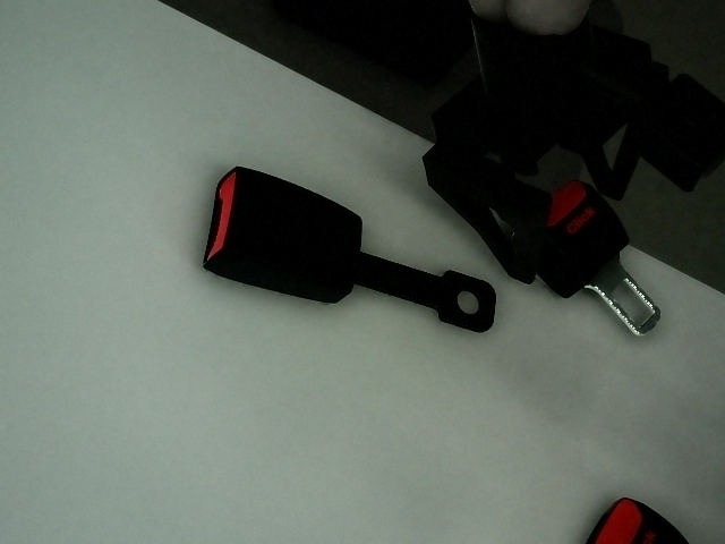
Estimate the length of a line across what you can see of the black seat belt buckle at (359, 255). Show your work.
Actual size ≈ 15.6 cm
Edges: (212, 217), (495, 291)
Apparent size = √((495 − 212)² + (291 − 217)²) = 293 px
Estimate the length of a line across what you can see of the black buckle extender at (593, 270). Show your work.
Actual size ≈ 4.8 cm
Edges: (565, 299), (628, 236)
Apparent size = √((628 − 565)² + (299 − 236)²) = 89 px
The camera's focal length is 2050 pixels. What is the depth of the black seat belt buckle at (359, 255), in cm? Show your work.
Distance = focal length × actual size ÷ apparent size = 2050 × 15.6 ÷ 293 = 109.1 cm
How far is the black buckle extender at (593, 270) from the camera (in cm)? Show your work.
Distance = focal length × actual size ÷ apparent size = 2050 × 4.8 ÷ 89 = 110.6 cm
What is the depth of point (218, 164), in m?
1.04
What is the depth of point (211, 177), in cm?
104.1
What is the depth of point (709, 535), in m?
1.07
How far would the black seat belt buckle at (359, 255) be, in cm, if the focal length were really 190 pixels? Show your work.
Distance = focal length × actual size ÷ apparent size = 190 × 15.6 ÷ 293 = 10.1 cm
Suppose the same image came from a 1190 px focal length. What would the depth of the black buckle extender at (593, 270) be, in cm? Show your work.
Distance = focal length × actual size ÷ apparent size = 1190 × 4.8 ÷ 89 = 64.2 cm
